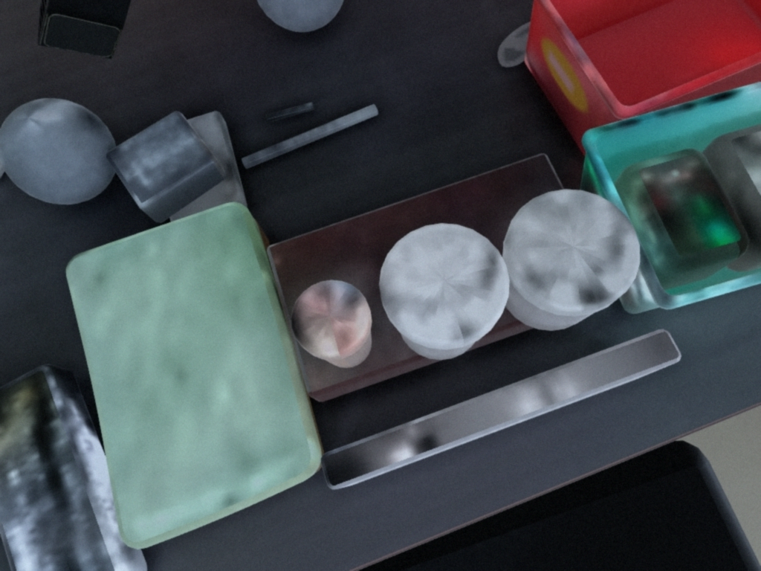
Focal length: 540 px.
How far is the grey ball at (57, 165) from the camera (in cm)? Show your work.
Physical size ≈ 5.5 cm
Edge pixels: (57, 99), (57, 204)
Size in pixels = 204 − 99 = 105 px
Distance from the camera = focal length × physical size / size in pixels = 540 × 5.5 / 105 = 28.3 cm
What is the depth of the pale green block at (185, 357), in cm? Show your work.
Physical size ≈ 13.8 cm
Edge pixels: (152, 228), (227, 515)
Size in pixels = √((227 − 152)² + (515 − 228)²) = 297 px
Distance from the camera = focal length × physical size / size in pixels = 540 × 13.8 / 297 = 25.1 cm
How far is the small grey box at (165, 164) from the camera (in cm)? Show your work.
Physical size ≈ 4.7 cm
Edge pixels: (128, 191), (202, 140)
Size in pixels = √((202 − 128)² + (191 − 140)²) = 90 px
Distance from the camera = focal length × physical size / size in pixels = 540 × 4.7 / 90 = 28.2 cm
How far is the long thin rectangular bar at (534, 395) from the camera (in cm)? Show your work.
Physical size ≈ 15.3 cm
Edge pixels: (324, 474), (675, 344)
Size in pixels = √((675 − 324)² + (474 − 344)²) = 374 px
Distance from the camera = focal length × physical size / size in pixels = 540 × 15.3 / 374 = 22.1 cm
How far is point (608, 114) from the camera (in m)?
0.260
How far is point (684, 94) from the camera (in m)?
0.252
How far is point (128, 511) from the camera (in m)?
0.223
